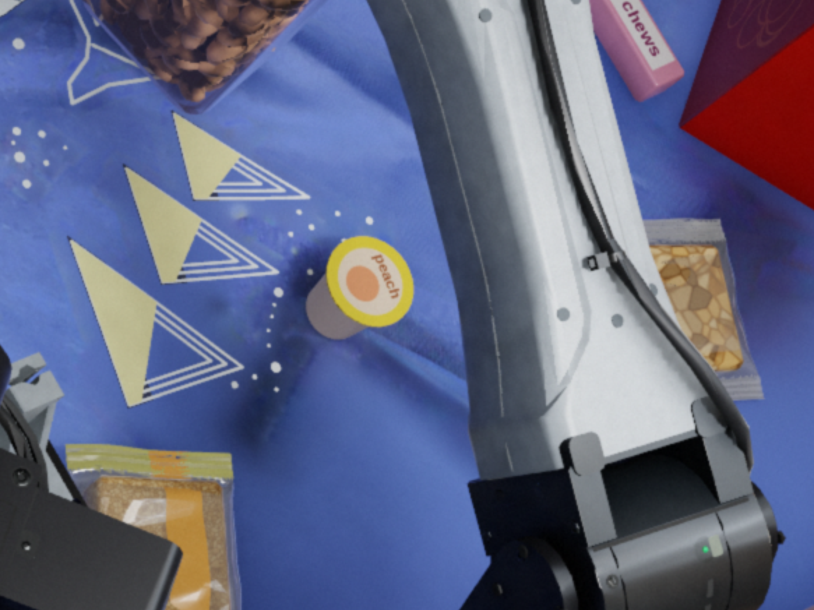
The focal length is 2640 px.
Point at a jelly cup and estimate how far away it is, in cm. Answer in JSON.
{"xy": [363, 285], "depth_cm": 109.0}
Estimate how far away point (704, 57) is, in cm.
125.8
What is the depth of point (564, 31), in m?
0.793
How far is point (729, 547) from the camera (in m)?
0.793
